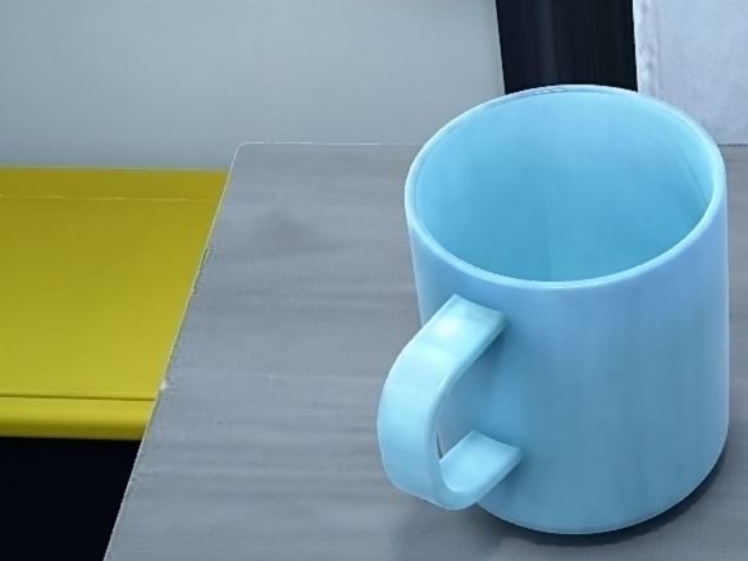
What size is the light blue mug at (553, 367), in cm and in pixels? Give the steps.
Actual size ≈ 13.6 cm
Opposite edges: (553, 85), (553, 532)
Size in the image = 532 − 85 = 447 px
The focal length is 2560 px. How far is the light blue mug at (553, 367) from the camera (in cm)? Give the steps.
Depth = focal length × actual size / size in the image = 2560 × 13.6 / 447 = 77.9 cm
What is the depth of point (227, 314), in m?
0.879
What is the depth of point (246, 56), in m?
1.247
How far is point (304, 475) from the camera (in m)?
0.820
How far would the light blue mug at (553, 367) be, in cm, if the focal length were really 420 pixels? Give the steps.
Depth = focal length × actual size / size in the image = 420 × 13.6 / 447 = 12.8 cm
